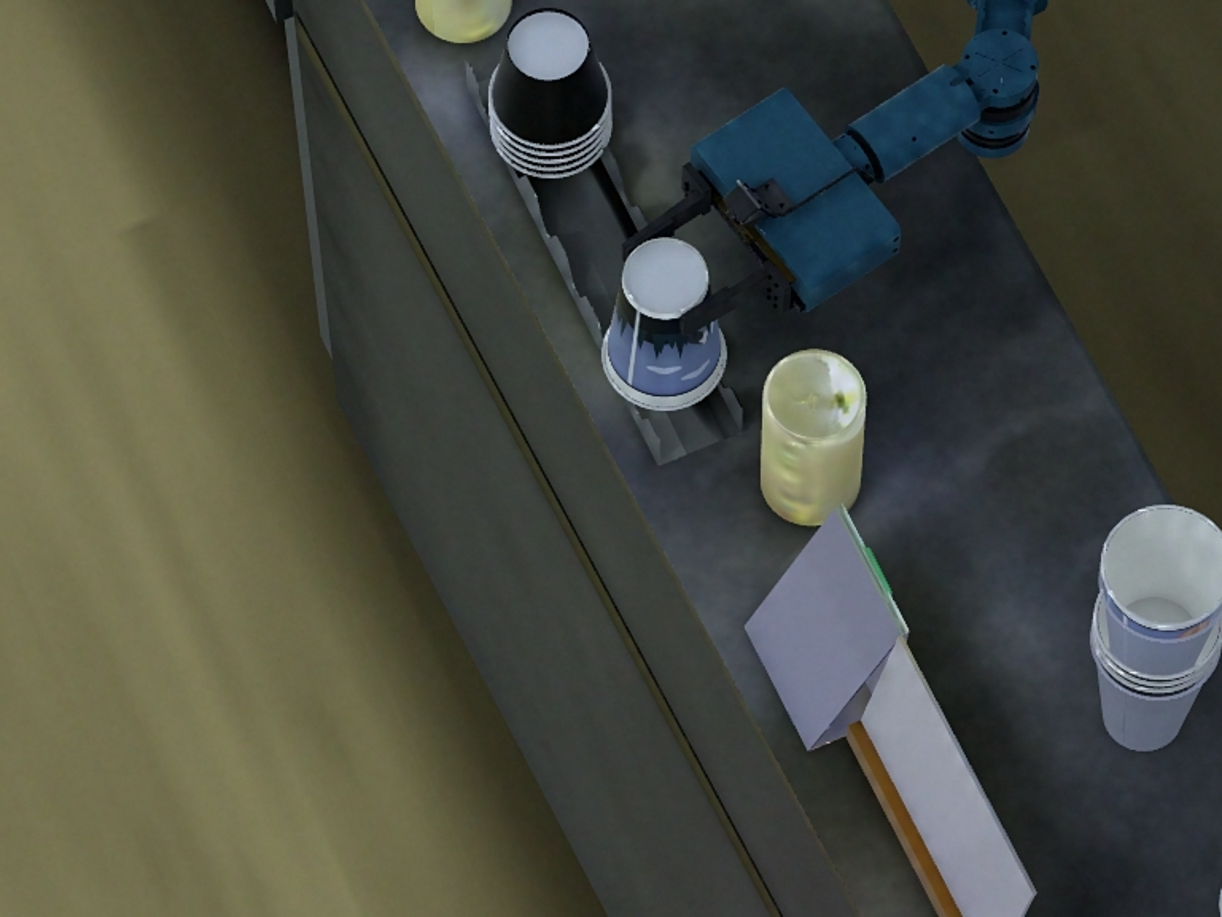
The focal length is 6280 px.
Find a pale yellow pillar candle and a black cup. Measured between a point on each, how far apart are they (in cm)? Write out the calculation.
Pale yellow pillar candle: pixel (794, 440), depth ≈ 442.6 cm
Black cup: pixel (548, 58), depth ≈ 455.5 cm
Difference in the image plane ≈ 33.0 cm
Depth difference = 455.5 - 442.6 = 12.9 cm
Total distance = √(difference in the image plane² + depth difference²) = √(33.0² + 12.9²) = 35.4 cm
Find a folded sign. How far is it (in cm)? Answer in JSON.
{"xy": [813, 634], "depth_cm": 444.9}
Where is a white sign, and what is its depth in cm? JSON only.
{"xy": [937, 814], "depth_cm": 438.5}
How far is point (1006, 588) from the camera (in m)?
4.537
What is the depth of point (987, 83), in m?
4.530
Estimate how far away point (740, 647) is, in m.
4.513
